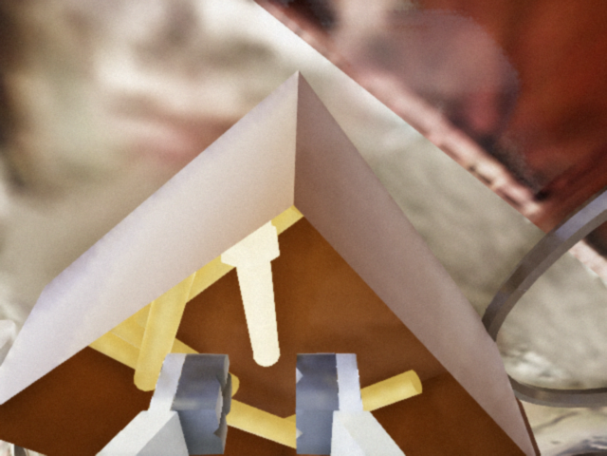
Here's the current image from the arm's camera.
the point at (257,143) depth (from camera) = 84 millimetres
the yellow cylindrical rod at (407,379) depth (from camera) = 151 millimetres
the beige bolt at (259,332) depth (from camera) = 122 millimetres
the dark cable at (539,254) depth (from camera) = 124 millimetres
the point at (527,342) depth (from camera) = 161 millimetres
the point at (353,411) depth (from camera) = 97 millimetres
